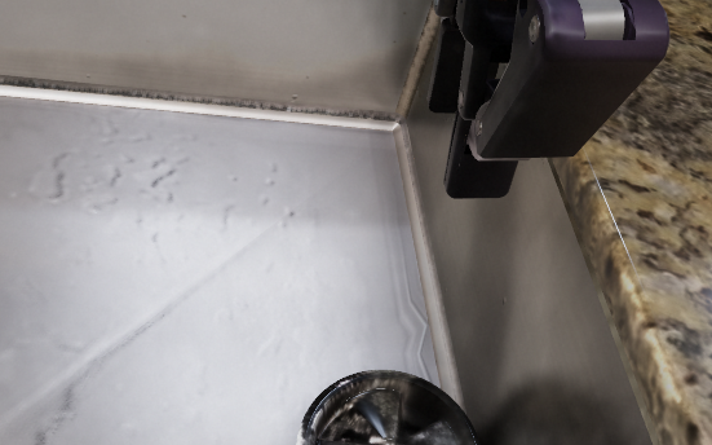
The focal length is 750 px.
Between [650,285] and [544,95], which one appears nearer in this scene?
[544,95]

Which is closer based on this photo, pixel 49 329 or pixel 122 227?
pixel 49 329

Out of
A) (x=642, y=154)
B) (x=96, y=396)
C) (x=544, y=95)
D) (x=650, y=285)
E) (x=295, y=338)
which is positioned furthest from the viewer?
(x=295, y=338)

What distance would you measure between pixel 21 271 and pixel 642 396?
0.983 ft

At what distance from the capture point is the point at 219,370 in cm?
36.7

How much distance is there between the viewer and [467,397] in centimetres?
36.1

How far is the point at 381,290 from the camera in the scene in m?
0.41

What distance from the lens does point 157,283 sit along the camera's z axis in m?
0.39

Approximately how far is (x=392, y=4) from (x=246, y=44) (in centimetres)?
8.9

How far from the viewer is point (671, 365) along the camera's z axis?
21.9cm

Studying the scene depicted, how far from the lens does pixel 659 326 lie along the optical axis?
228mm

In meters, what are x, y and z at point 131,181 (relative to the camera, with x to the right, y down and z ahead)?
(-0.128, -0.023, 0.432)

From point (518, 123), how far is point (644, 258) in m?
0.09

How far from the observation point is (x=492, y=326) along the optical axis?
1.108ft

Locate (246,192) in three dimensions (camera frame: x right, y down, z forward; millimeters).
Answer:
(-64, -18, 444)

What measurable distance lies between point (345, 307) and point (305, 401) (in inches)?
2.37

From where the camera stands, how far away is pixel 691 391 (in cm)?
21.3
